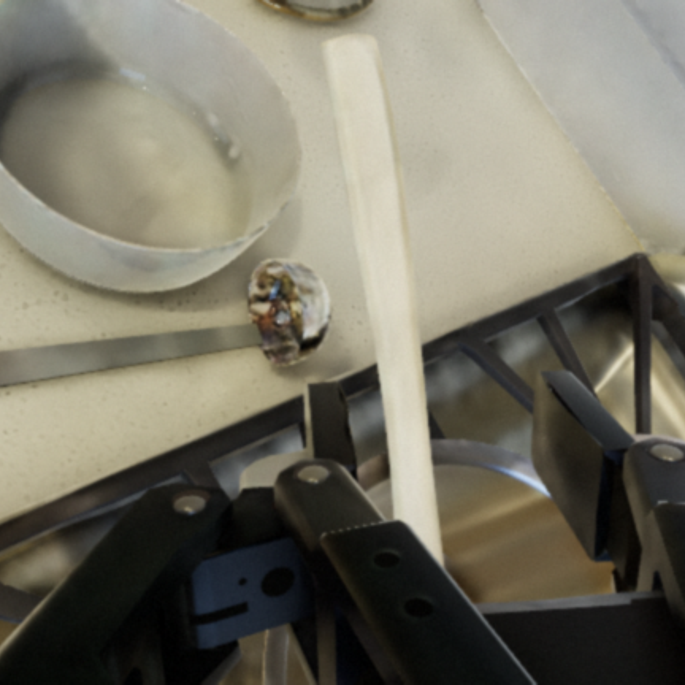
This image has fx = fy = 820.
Only counting the approach direction, the spatula at column 381, row 187 is forward of the fingertip plane by 10.7 centimetres.
Only counting the approach direction, the grey round container at column 121, row 149 is forward of the fingertip plane by 34.1 centimetres.
Only counting the approach direction, the steel ladle at column 287, row 319 is forward of the fingertip plane by 29.7 centimetres.
Only counting the approach direction, the spot at pixel column 516, row 413 is forward of the fingertip plane by 34.6 centimetres.
Only counting the approach direction, the spot at pixel column 22, row 416 is forward of the fingertip plane by 21.1 centimetres.
Only counting the approach direction, the spot at pixel column 164, row 370 is forward of the fingertip plane by 25.5 centimetres.
The side of the gripper that the grey round container at column 121, row 149 is on is the left.
